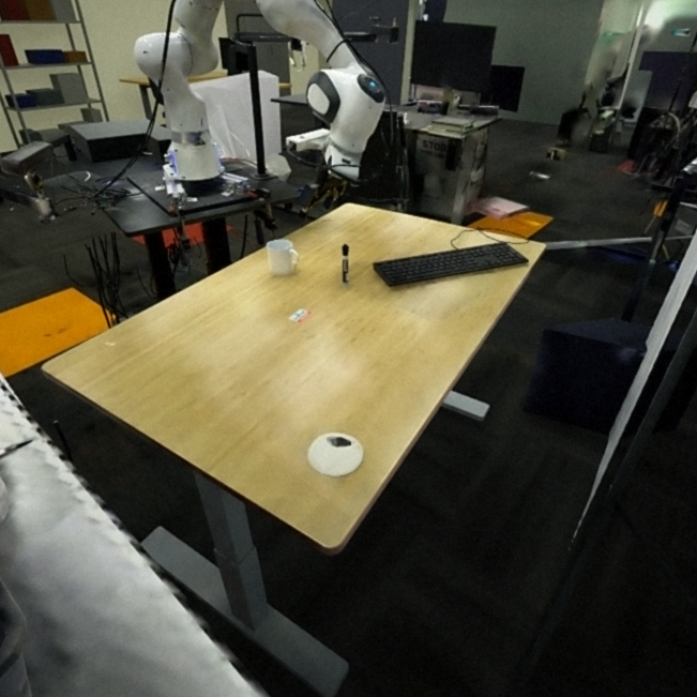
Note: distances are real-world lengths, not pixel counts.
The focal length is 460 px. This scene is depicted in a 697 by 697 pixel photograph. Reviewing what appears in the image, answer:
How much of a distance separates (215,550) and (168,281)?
63.72 inches

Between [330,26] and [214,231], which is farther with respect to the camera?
[214,231]

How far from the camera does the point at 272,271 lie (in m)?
1.301

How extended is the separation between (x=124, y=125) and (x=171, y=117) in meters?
0.854

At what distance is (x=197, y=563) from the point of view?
1365 mm

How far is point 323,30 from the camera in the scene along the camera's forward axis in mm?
1008

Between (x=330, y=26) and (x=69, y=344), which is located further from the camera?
(x=69, y=344)

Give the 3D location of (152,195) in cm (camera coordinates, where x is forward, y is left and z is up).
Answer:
(146.4, 63.1, 49.5)

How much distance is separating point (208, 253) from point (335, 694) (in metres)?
1.288

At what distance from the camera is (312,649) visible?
118.9cm

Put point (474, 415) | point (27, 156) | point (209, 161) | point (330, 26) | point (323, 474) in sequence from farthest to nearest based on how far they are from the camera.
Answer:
1. point (474, 415)
2. point (209, 161)
3. point (330, 26)
4. point (27, 156)
5. point (323, 474)

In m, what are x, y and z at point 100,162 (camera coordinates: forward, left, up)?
(1.829, 1.006, 0.756)

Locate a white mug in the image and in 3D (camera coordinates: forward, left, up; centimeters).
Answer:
(278, 255), at (125.9, 19.1, 25.7)

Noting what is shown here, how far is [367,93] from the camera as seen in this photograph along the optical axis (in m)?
0.903

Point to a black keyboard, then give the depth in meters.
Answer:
(470,263), 1.317 meters

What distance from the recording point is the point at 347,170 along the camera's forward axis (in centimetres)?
99.0

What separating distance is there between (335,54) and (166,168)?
0.737 m

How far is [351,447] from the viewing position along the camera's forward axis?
0.791 m

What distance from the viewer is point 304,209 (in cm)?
109.1
